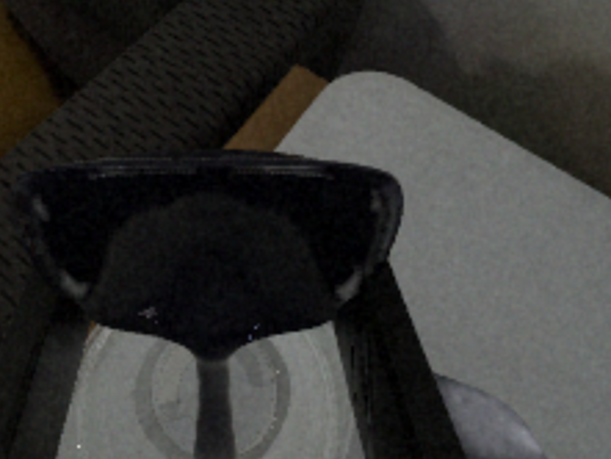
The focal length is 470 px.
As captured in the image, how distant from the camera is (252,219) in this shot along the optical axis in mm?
85

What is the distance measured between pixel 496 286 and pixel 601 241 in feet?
0.25

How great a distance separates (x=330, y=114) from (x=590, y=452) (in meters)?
0.24

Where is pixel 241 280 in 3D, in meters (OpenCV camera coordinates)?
(-0.016, 0.011, 0.106)

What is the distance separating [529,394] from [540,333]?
0.116ft

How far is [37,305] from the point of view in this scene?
0.07 m

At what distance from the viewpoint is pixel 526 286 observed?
0.32 metres

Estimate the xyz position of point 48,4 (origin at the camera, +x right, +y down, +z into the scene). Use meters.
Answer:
(-0.369, -0.323, 0.569)

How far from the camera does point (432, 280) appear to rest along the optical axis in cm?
31.2

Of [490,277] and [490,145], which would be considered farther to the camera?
[490,145]

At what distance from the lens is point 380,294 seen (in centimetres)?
8.5

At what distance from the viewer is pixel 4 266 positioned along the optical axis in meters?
0.31

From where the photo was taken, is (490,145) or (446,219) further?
(490,145)

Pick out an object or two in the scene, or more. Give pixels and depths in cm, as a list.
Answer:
- dark spoon (247, 250): 9.6 cm

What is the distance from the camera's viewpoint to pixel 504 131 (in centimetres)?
63.8

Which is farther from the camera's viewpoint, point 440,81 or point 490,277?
point 440,81

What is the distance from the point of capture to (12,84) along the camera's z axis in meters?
0.41
